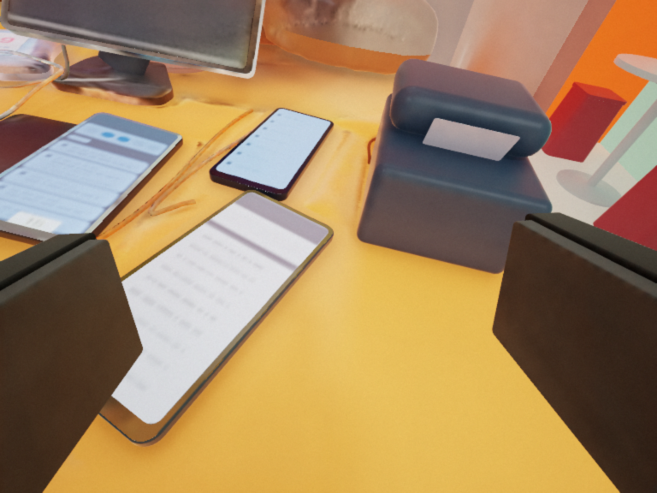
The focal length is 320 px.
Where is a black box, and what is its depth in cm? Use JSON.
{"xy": [431, 134], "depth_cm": 22.9}
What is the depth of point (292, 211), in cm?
26.0
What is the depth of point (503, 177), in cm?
22.1
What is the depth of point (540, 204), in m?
0.206
